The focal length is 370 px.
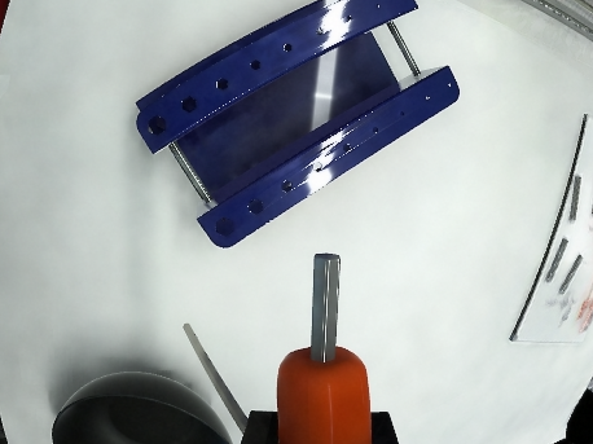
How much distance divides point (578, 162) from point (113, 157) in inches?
19.46

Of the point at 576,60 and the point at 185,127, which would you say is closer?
the point at 185,127

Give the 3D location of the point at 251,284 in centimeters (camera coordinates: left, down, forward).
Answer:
(3.8, 5.3, 31.4)

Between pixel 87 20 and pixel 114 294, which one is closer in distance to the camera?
pixel 87 20

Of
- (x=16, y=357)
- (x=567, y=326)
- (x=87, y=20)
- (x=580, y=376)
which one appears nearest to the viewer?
(x=87, y=20)

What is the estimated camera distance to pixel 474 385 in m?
0.412

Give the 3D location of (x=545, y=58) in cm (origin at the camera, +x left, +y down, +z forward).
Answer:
(-27.7, -18.2, 32.5)

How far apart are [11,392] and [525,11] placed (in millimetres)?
663

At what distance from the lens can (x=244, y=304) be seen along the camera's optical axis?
317 mm

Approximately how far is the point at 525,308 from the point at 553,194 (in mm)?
145

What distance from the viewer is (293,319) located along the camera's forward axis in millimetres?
330

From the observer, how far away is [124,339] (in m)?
0.301

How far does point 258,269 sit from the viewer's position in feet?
1.023

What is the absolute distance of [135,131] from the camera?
0.264m

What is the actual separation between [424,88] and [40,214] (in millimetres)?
305

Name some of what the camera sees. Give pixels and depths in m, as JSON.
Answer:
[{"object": "small whiteboard", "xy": [571, 319], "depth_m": 0.427}, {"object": "blue metal bracket", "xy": [273, 144], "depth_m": 0.287}]

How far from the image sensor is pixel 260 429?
0.220 ft

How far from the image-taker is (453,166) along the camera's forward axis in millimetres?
329
